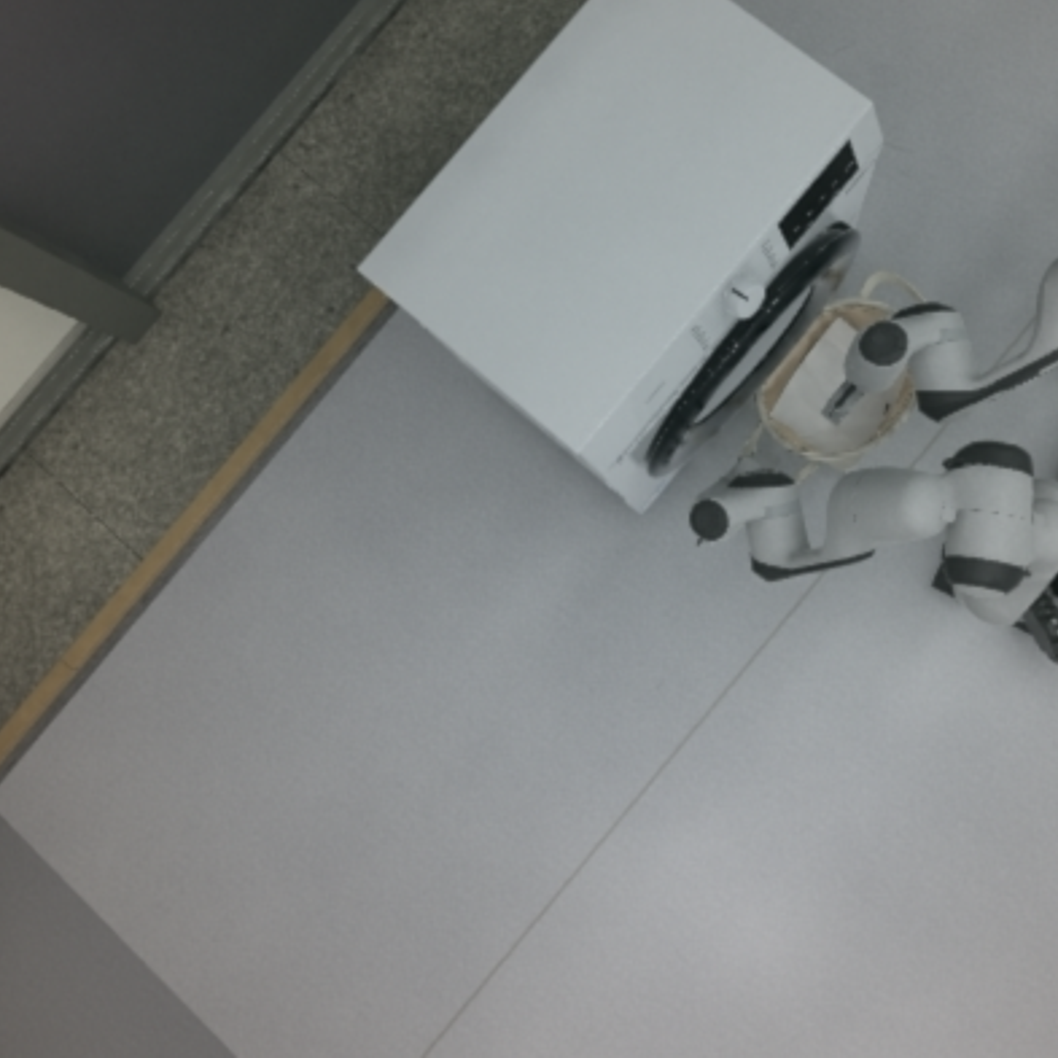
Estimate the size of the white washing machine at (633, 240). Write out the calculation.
Actual size ≈ 61.5 cm
Endpoints: (500, 395), (799, 48)
Size in pixels = √((799 − 500)² + (395 − 48)²) = 458 px
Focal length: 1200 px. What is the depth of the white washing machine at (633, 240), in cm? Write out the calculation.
Depth = focal length × actual size / size in pixels = 1200 × 61.5 / 458 = 161.1 cm
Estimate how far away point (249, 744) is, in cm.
240.2
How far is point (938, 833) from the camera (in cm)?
221.6
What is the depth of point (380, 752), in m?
2.366
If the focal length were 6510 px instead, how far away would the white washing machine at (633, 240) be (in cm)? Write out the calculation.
Depth = focal length × actual size / size in pixels = 6510 × 61.5 / 458 = 874.2 cm
